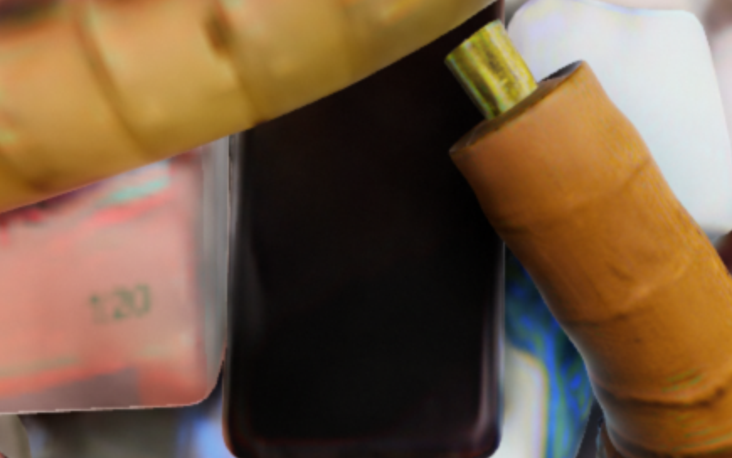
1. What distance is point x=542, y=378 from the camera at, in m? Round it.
It's about 0.17 metres away.
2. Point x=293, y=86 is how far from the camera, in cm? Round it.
Approximately 11 centimetres.
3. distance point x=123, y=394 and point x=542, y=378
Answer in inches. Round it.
Around 5 inches, point to point.
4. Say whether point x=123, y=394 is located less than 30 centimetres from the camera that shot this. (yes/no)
yes
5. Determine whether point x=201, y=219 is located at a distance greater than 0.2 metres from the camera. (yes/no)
no
